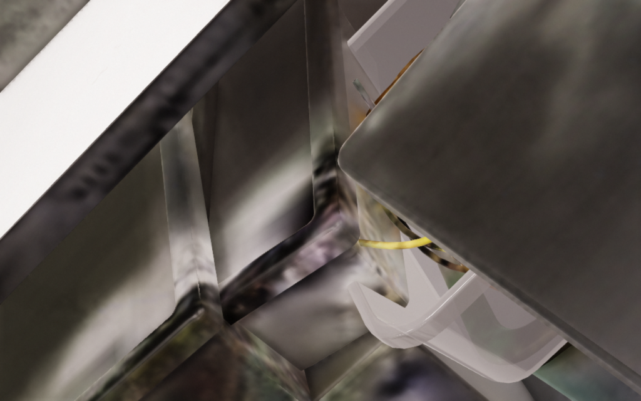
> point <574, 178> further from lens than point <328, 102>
nope
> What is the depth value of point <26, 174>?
around 73.2 centimetres
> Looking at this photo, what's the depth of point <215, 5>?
around 67.6 centimetres
